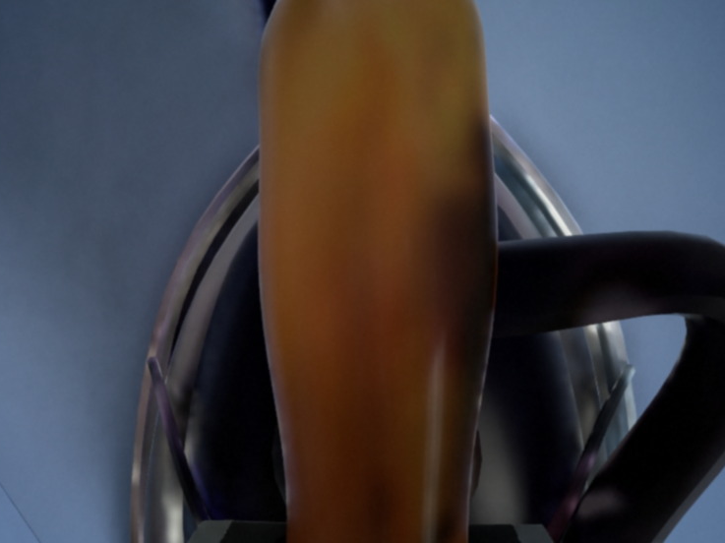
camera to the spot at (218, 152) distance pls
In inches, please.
About 6.6 inches from the camera.
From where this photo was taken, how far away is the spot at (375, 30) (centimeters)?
It's about 6.3 centimeters away.
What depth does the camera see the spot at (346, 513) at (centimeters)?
Estimated at 6.2 centimeters.
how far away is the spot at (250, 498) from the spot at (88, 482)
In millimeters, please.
Straight line: 93 millimeters.
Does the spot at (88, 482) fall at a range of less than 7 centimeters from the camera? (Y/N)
N
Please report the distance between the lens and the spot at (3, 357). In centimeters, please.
The spot at (3, 357) sits about 17.5 centimeters away.
